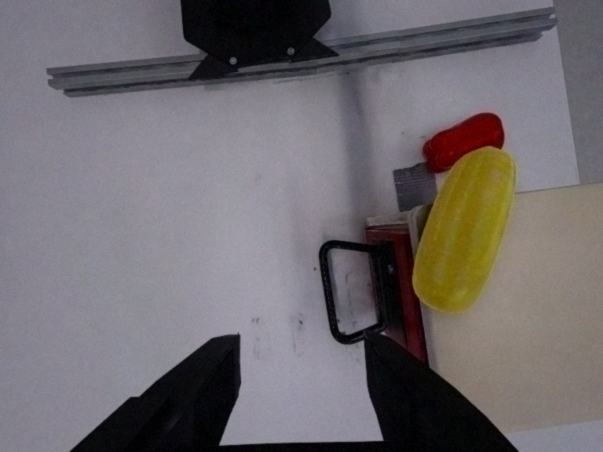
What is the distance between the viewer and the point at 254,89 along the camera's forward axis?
0.748 ft

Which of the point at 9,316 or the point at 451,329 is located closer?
the point at 451,329

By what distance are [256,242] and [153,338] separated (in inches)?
6.62

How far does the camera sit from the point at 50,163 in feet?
0.744

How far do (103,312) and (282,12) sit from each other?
15.75 inches

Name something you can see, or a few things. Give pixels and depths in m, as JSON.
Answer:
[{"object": "yellow vegetable", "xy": [465, 246], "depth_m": 0.087}]

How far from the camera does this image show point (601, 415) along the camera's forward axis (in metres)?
0.115

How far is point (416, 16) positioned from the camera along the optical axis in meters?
0.230

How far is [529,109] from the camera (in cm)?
22.6

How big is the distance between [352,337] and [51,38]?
50.1 centimetres

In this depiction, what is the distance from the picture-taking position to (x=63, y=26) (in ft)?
0.758

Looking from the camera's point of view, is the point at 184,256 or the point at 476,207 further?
the point at 184,256

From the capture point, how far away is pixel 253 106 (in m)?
0.227

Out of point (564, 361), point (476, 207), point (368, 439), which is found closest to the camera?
point (476, 207)

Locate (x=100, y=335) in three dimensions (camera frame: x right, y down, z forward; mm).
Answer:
(-241, 131, 221)

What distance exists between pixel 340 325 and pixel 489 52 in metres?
0.382

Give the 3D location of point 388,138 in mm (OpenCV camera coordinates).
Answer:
(106, -107, 226)

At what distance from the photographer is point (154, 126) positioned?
0.227m
